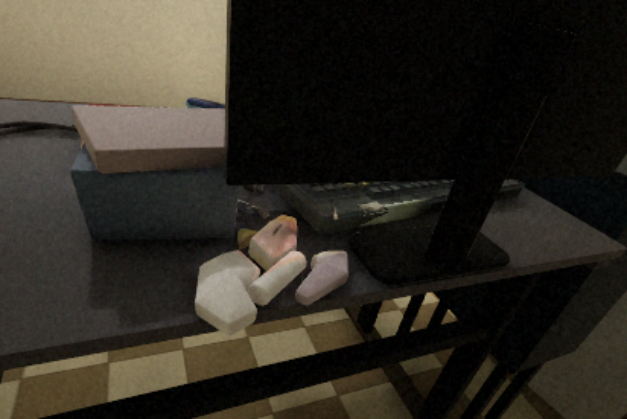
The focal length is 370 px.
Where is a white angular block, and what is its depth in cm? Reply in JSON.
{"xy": [233, 300], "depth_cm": 33.1}
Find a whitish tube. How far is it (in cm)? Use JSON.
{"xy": [259, 290], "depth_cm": 34.9}
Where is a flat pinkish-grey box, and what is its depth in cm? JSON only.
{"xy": [146, 147], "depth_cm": 34.4}
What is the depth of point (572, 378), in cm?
119.6
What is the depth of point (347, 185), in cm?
53.3
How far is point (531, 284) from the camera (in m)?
0.757
